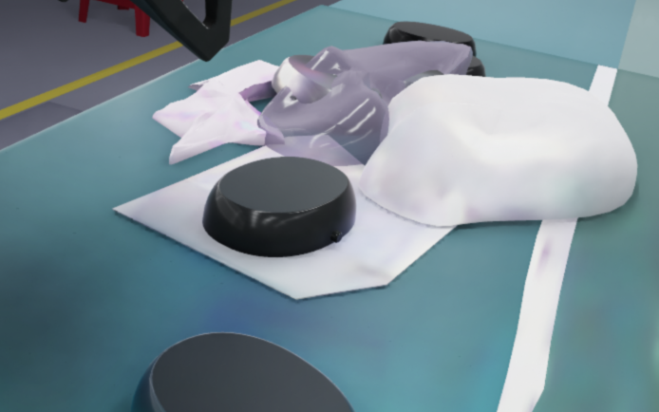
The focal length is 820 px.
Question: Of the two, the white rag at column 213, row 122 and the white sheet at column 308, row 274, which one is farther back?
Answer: the white rag

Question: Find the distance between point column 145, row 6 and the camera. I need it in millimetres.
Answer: about 278mm

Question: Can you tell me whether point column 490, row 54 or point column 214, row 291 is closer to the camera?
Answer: point column 214, row 291

